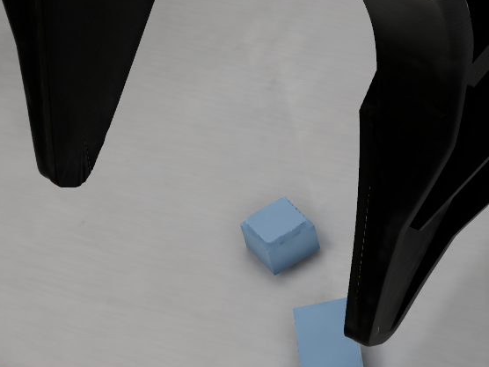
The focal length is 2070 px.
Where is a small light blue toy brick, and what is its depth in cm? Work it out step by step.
Location: (283, 230)
Edge pixels: (263, 207), (296, 262)
Size in the image = √((296 − 263)² + (262 − 207)²) = 64 px
True size ≈ 1.8 cm
Distance = focal length × true size ÷ size in the image = 2070 × 1.8 ÷ 64 = 58.2 cm
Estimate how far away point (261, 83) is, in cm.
65.1
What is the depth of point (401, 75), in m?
0.381
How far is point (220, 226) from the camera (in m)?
0.612
